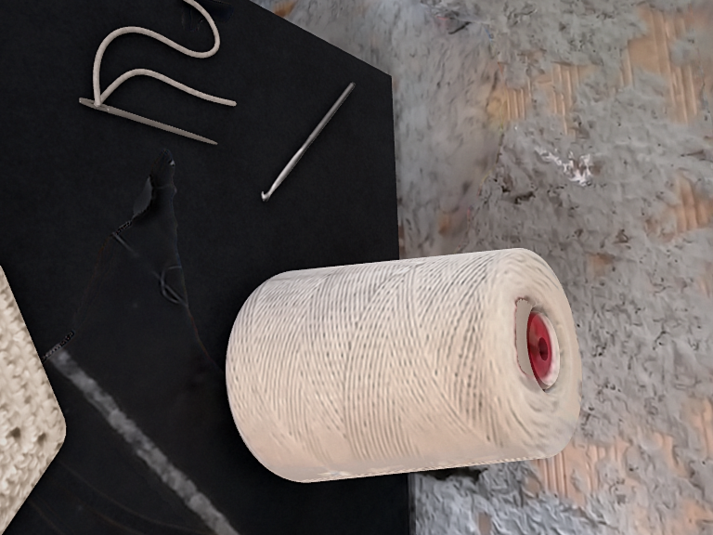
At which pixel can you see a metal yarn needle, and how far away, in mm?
(159, 124), 353 mm

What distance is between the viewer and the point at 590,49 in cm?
45.4

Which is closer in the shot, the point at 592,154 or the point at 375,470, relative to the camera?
the point at 375,470

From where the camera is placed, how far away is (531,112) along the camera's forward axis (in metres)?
0.477

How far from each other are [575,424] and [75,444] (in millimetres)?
236

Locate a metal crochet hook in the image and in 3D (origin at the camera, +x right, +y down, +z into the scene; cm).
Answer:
(290, 165), at (-4.5, -6.8, 42.7)

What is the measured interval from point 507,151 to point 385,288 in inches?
8.83

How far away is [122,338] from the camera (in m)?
0.319

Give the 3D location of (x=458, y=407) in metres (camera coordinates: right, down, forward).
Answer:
(0.043, 0.060, 0.270)

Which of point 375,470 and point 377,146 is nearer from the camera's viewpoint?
point 375,470

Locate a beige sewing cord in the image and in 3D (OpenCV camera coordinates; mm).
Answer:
(202,10), at (-95, -158, 391)

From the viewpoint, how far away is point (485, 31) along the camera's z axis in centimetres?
50.8

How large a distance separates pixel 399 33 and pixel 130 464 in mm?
421

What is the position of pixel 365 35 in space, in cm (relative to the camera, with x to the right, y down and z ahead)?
(0.8, -21.5, 58.8)

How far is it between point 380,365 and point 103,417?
0.448ft

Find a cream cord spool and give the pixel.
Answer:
(359,347)

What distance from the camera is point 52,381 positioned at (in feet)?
0.951

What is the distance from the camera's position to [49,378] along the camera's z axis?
289mm

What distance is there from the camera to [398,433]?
29.1 cm

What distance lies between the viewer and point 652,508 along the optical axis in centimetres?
38.4

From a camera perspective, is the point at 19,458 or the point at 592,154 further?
the point at 592,154
